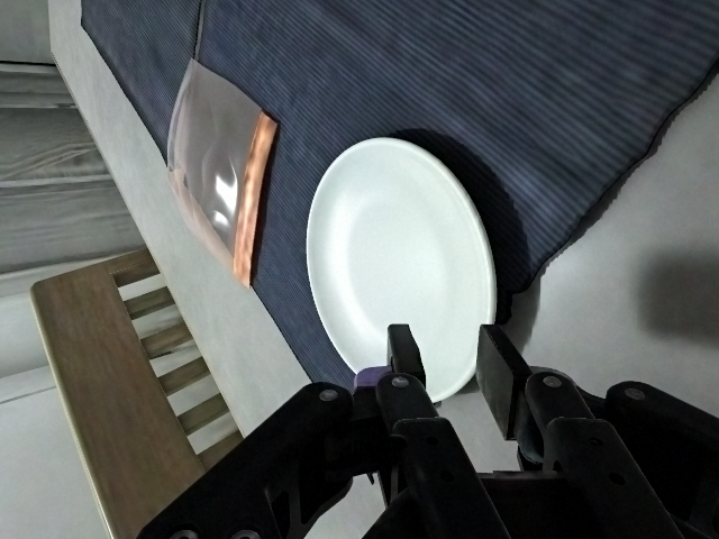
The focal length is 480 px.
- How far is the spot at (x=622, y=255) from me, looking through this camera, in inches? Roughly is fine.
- 7 in
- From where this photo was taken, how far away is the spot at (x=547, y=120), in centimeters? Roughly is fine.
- 18 cm
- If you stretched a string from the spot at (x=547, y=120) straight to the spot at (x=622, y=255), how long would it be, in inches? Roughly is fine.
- 2 in
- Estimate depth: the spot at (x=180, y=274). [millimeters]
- 541 mm
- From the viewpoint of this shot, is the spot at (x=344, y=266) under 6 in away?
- no
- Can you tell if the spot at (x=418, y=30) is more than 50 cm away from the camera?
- no
